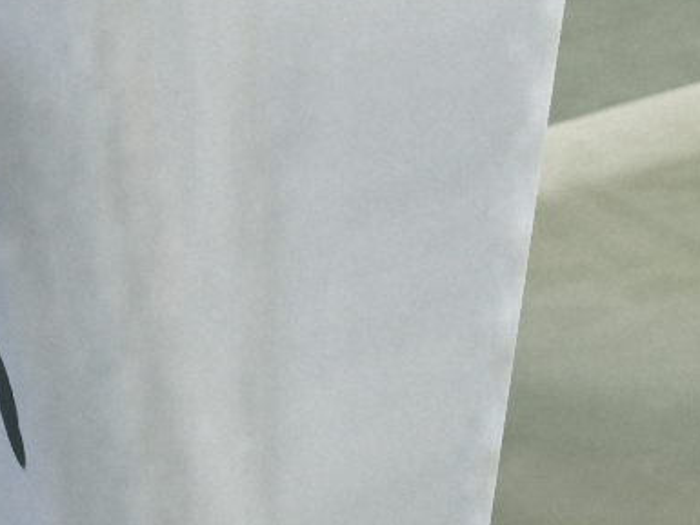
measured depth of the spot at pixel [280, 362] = 42.5 inches
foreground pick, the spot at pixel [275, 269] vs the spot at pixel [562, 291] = The spot at pixel [275, 269]
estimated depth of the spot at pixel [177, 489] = 43.6 inches
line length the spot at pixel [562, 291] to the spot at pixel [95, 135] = 32.7 inches
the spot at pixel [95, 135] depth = 39.9 inches
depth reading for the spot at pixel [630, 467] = 61.0 inches
